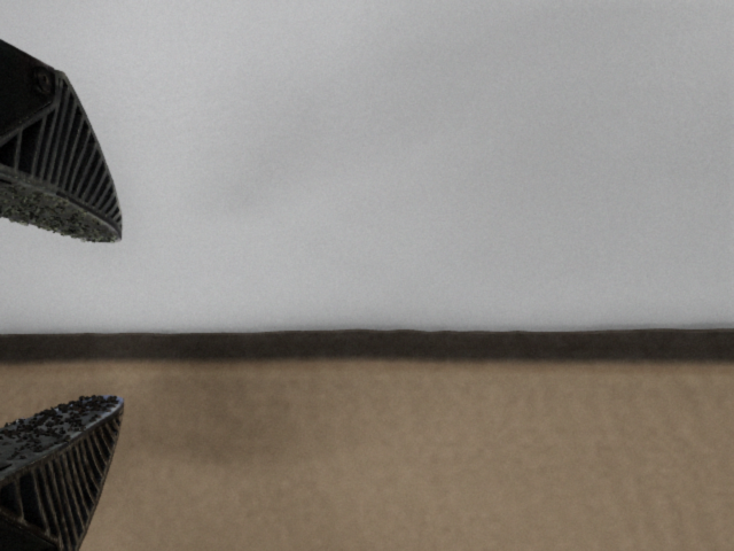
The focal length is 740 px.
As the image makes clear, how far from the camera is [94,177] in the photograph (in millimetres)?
172

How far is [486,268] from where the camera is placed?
0.215 meters

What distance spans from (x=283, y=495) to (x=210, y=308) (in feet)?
0.199

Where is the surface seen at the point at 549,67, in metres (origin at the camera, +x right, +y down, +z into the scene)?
(0.056, -0.064, 0.228)

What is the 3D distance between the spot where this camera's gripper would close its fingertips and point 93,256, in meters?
0.038

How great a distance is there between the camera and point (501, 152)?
0.732 feet

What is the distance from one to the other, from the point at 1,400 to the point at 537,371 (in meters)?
0.150

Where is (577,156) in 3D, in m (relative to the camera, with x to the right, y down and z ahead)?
(0.062, -0.035, 0.220)

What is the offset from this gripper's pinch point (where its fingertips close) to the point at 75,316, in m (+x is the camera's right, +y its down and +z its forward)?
(-0.019, 0.001, 0.026)

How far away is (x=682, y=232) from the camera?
0.690 ft

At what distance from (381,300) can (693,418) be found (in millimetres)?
88

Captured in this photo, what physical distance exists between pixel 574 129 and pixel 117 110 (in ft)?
0.477

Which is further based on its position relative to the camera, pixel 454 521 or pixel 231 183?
pixel 231 183

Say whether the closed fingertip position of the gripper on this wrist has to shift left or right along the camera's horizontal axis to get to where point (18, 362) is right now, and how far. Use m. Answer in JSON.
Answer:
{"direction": "left", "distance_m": 0.032}

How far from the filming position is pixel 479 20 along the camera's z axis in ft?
0.770

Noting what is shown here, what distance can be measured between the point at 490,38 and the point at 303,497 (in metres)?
0.148

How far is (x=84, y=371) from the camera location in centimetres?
21.3

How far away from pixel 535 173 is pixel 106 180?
0.394ft

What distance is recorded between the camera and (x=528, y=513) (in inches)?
7.39

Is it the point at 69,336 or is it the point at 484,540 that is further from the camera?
the point at 69,336

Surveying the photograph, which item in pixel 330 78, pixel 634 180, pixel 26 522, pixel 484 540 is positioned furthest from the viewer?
pixel 330 78

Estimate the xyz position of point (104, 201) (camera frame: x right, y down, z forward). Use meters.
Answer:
(-0.063, -0.018, 0.180)

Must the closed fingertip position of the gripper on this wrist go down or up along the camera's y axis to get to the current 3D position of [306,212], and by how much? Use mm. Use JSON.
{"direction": "up", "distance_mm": 30}

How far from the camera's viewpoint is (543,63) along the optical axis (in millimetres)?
228

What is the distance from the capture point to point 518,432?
19.2 centimetres

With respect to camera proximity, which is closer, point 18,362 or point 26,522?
point 26,522

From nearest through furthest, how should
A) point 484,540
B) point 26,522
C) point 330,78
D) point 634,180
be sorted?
point 26,522
point 484,540
point 634,180
point 330,78
